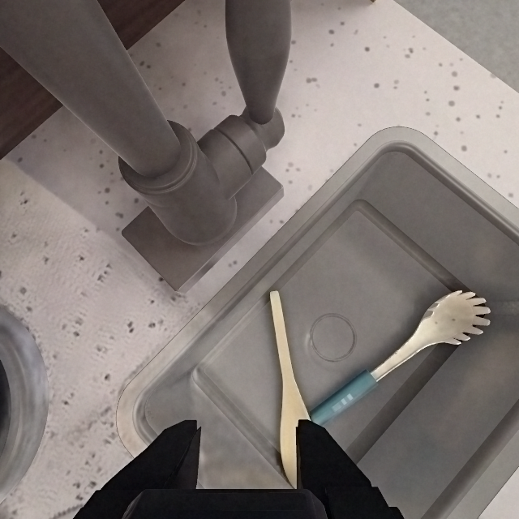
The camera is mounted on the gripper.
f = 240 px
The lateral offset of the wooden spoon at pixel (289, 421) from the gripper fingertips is 2.9 centimeters right.
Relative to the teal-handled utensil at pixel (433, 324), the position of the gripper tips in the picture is lower.
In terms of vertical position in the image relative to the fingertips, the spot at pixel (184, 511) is further down.
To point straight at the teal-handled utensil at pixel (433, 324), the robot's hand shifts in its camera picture up.
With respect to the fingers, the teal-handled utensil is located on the right.
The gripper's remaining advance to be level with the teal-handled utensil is 11.0 centimeters.
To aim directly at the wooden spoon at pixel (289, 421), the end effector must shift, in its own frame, down.
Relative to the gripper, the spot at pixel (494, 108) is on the right.
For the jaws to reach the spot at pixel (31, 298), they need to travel 14.1 centimeters left, 5.0 centimeters up and 5.8 centimeters forward.
